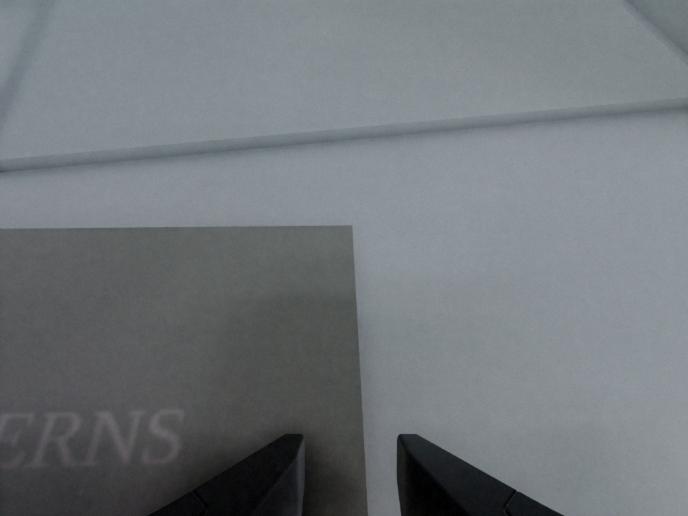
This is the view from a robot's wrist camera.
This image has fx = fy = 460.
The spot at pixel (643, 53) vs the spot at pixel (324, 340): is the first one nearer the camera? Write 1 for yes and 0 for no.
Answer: 0
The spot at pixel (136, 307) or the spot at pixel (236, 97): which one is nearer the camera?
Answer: The spot at pixel (136, 307)
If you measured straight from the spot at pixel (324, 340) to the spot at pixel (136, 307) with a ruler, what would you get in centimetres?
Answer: About 5.6 centimetres
